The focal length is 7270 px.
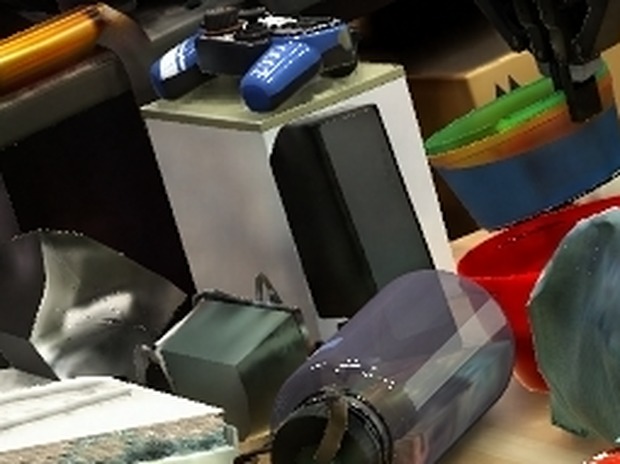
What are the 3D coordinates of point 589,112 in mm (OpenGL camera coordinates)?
(164, 70, -4260)

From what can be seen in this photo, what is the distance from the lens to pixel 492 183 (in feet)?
14.01

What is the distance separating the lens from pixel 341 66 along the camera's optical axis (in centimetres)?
456.8

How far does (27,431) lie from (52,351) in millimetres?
154

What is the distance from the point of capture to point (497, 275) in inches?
172.15

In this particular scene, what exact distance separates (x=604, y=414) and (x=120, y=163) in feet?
4.58

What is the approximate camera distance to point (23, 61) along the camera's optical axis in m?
4.93

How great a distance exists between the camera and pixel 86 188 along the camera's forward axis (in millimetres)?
5442

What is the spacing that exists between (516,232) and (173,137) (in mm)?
325

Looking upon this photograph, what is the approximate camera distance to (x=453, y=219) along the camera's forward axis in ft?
17.09

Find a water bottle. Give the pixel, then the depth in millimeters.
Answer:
(421, 365), 4178 millimeters

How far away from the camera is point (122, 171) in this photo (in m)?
5.46

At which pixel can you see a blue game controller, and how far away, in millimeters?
[273, 66], 4524 millimeters

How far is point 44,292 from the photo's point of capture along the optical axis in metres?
4.49

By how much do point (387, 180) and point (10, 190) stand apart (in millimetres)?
997

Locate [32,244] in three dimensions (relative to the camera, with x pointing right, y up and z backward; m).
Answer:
(-0.172, -0.008, -4.506)
